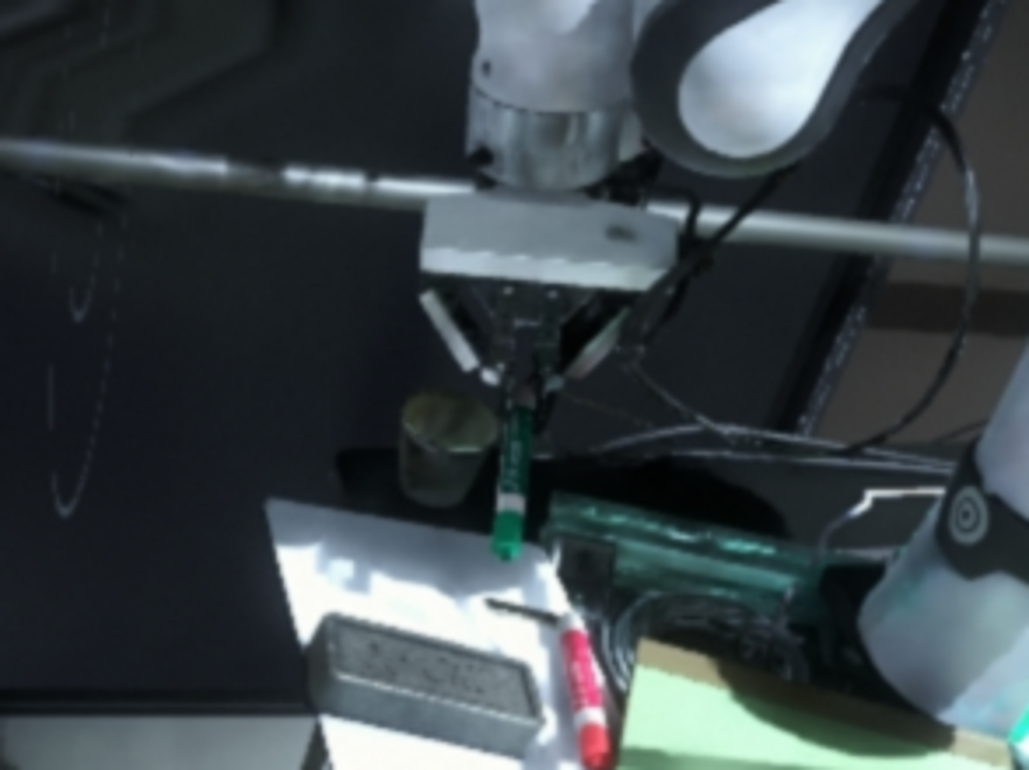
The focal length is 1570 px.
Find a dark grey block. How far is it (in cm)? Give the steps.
Location: (449, 705)
Edges: (305, 657), (545, 717)
Size in the image = √((545 - 305)² + (717 - 657)²) = 247 px
Physical size ≈ 13.3 cm
Distance from the camera = focal length · physical size / size in the image = 1570 · 13.3 / 247 = 84.5 cm
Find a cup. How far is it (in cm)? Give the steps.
Location: (432, 481)
Edges: (449, 388), (449, 511)
Size in the image = 511 - 388 = 123 px
Physical size ≈ 8.6 cm
Distance from the camera = focal length · physical size / size in the image = 1570 · 8.6 / 123 = 109.8 cm
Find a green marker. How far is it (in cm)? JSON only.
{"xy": [519, 397], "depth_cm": 98.6}
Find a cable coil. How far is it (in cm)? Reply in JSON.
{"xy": [666, 603], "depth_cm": 102.5}
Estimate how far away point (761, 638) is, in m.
1.020
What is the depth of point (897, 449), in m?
1.284
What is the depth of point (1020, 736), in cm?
91.4
